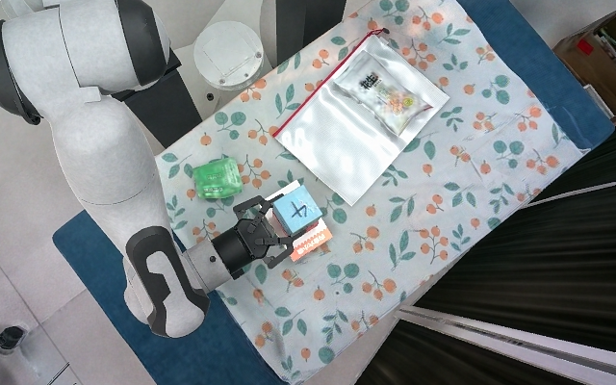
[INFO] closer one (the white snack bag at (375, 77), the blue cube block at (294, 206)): The blue cube block.
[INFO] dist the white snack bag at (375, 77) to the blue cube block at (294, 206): 1.3 feet.
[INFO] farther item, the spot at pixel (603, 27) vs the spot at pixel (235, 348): The spot at pixel (603, 27).
